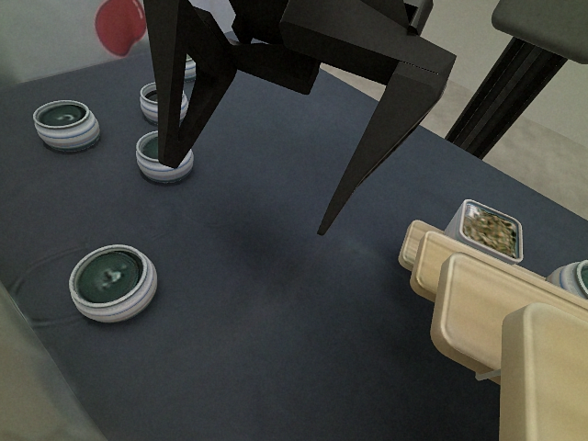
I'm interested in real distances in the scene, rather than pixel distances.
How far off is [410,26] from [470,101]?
0.671 meters

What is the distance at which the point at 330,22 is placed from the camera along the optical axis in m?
0.115

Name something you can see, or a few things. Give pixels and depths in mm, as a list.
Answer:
- round white pot [99,288]: 237 mm

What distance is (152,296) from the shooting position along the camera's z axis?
260mm

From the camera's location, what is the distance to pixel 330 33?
0.372ft

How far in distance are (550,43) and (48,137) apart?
695mm

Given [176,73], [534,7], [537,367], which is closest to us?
[537,367]

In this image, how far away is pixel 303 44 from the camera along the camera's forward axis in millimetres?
127

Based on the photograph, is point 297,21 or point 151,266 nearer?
point 297,21

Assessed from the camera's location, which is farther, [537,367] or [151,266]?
[151,266]

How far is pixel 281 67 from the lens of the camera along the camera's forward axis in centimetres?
16.5

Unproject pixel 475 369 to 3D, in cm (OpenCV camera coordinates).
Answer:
(7.7, 6.3, 12.3)

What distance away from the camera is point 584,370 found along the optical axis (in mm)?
73

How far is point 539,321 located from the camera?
0.263 feet

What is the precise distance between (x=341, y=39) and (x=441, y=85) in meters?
0.042

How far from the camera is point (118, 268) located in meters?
0.250

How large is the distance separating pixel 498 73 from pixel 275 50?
2.031 ft

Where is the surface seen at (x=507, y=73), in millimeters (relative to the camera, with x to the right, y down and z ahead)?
(427, -295, 580)
